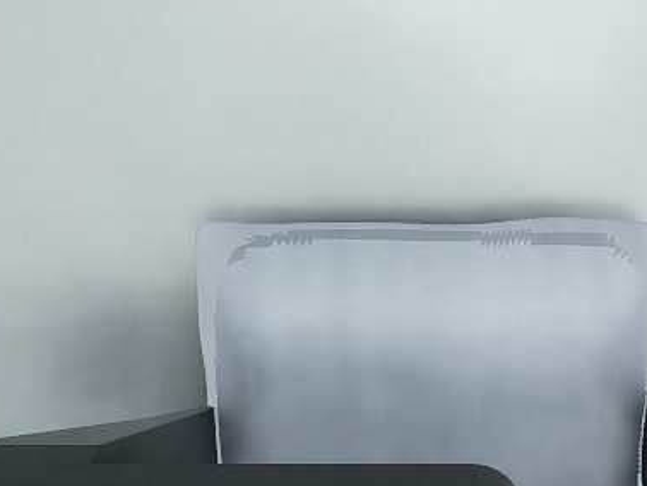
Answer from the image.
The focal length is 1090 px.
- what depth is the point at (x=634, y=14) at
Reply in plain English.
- 20.1 centimetres or so.
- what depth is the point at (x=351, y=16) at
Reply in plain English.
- 20.5 centimetres or so.
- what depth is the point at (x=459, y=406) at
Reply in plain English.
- 18.9 centimetres or so.
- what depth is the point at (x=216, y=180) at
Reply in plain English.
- 21.5 centimetres or so.
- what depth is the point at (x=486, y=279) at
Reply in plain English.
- 18.8 centimetres or so.
